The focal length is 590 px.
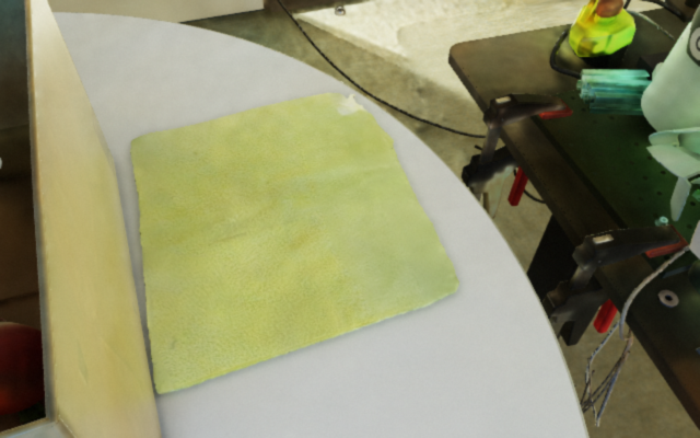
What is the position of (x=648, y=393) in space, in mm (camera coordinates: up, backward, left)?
(-386, -1303, -660)

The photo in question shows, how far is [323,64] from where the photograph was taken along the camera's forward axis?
207.3 cm

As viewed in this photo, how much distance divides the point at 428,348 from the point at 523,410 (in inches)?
4.02

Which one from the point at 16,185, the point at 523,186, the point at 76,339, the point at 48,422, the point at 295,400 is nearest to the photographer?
the point at 48,422

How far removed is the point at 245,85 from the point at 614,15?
0.510m

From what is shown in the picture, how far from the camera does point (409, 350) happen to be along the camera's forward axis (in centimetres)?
57.4

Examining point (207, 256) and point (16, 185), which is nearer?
point (207, 256)

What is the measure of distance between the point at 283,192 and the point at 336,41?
1.589m

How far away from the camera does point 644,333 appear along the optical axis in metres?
0.570

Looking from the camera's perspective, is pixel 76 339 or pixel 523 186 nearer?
pixel 76 339

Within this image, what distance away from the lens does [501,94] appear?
79.9 centimetres

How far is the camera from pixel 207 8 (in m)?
2.215

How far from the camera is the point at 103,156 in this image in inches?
25.85

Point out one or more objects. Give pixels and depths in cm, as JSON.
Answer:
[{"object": "cord", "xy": [662, 267], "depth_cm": 58.9}, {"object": "stop button", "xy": [603, 31], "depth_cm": 79.4}, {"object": "yellow-green towel", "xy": [319, 198], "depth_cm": 69.5}]

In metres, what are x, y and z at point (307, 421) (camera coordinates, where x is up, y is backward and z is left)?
(-0.182, -0.529, 0.038)

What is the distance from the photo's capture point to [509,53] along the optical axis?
2.822ft

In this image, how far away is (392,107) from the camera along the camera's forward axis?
74.97 inches

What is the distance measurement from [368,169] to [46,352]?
1.597 ft
